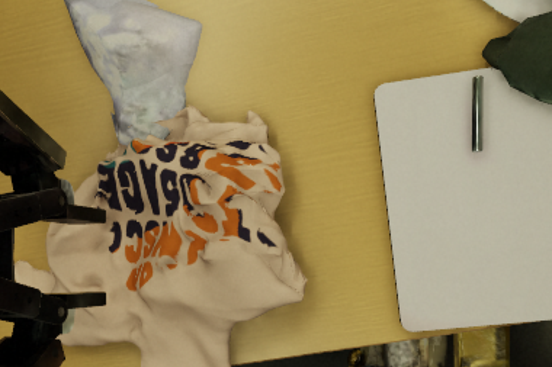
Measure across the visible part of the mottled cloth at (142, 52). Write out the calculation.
True span ≈ 9.9 cm
Endpoints: (94, 72), (201, 30)
Span in the image = √((201 − 94)² + (72 − 30)²) = 115 px
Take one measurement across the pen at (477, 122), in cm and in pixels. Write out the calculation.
True span ≈ 5.9 cm
Endpoints: (477, 75), (477, 152)
Span in the image = 152 − 75 = 77 px
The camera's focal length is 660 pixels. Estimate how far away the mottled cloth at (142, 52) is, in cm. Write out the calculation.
Distance from the camera = focal length × true span / span in the image = 660 × 9.9 / 115 = 56.8 cm
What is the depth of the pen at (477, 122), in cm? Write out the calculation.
Distance from the camera = focal length × true span / span in the image = 660 × 5.9 / 77 = 50.6 cm
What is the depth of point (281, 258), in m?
0.494
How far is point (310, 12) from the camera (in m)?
0.545
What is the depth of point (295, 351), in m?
0.543
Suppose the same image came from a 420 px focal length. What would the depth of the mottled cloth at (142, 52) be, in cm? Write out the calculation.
Distance from the camera = focal length × true span / span in the image = 420 × 9.9 / 115 = 36.2 cm
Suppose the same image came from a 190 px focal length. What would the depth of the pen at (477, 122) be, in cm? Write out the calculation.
Distance from the camera = focal length × true span / span in the image = 190 × 5.9 / 77 = 14.6 cm
